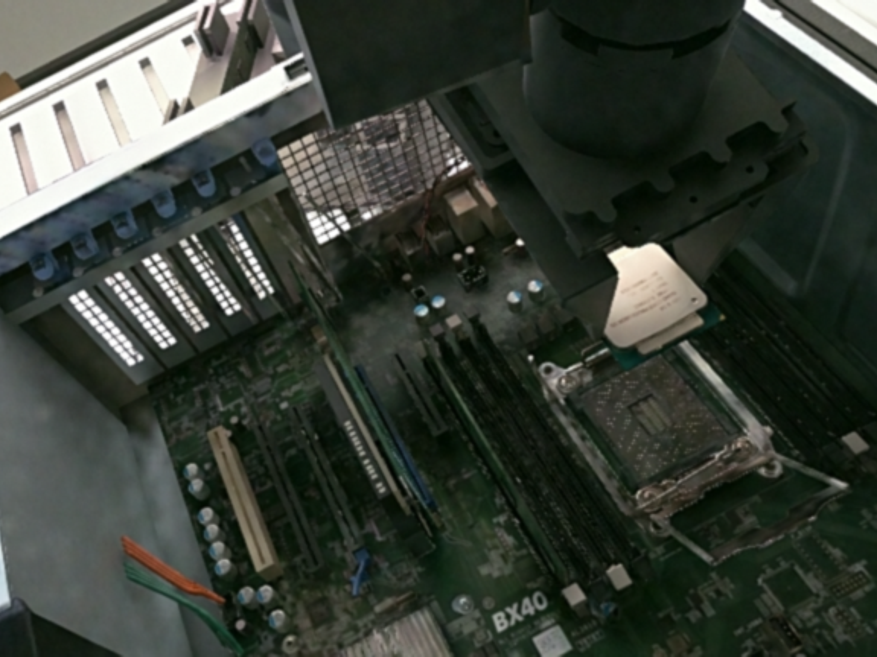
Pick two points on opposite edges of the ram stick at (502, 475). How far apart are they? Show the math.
Physical size: about 13.7 cm
Edges: (420, 338), (568, 585)
Apparent size = sqrt((568 - 420)^2 + (585 - 338)^2) = 288 px
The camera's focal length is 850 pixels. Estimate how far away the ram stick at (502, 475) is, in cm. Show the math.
Distance = focal length * physical size / apparent size = 850 * 13.7 / 288 = 40.4 cm
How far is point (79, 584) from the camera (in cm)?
32.8
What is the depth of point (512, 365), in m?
0.442
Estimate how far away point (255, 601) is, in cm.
40.1
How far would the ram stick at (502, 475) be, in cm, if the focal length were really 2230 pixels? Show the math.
Distance = focal length * physical size / apparent size = 2230 * 13.7 / 288 = 106.1 cm
